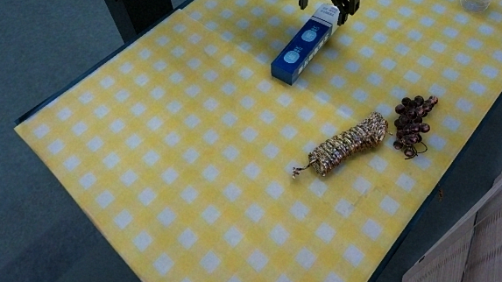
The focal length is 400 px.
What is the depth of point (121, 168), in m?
0.780
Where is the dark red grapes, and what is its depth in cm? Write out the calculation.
Location: (414, 110)
Edges: (394, 125), (430, 128)
Size in pixels = √((430 − 394)² + (128 − 125)²) = 36 px
True size ≈ 7.0 cm
Distance from the camera = focal length × true size / size in pixels = 400 × 7.0 / 36 = 77.8 cm
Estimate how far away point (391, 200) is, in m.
0.700
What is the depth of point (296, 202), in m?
0.713
